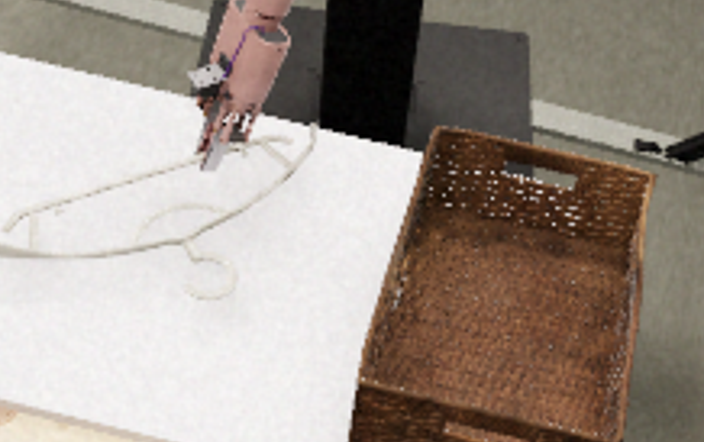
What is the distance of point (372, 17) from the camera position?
1901 millimetres

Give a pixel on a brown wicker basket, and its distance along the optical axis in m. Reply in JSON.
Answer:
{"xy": [550, 321], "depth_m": 1.427}

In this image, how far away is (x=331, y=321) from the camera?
1421 millimetres

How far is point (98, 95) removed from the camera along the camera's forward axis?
165.1 cm

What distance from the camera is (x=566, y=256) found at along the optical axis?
4.917ft

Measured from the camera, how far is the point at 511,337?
1.406 m

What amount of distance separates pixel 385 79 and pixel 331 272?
23.04 inches

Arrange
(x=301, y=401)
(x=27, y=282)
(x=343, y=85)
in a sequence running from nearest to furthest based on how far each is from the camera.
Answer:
(x=301, y=401) < (x=27, y=282) < (x=343, y=85)

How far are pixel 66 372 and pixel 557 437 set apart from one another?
50.9cm

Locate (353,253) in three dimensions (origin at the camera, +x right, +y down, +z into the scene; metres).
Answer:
(0.002, 0.038, 1.494)

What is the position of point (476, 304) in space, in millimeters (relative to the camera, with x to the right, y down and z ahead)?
(139, 94, 1438)

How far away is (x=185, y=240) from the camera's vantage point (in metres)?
1.430

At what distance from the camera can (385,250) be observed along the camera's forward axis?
1.501 meters

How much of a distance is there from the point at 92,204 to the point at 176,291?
166 millimetres

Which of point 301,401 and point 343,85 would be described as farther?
point 343,85

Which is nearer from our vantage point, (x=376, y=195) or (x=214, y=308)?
(x=214, y=308)

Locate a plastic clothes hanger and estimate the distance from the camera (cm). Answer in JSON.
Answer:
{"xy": [192, 246], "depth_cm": 142.2}

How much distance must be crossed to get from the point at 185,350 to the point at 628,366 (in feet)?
1.524

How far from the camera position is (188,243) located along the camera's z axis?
1424mm
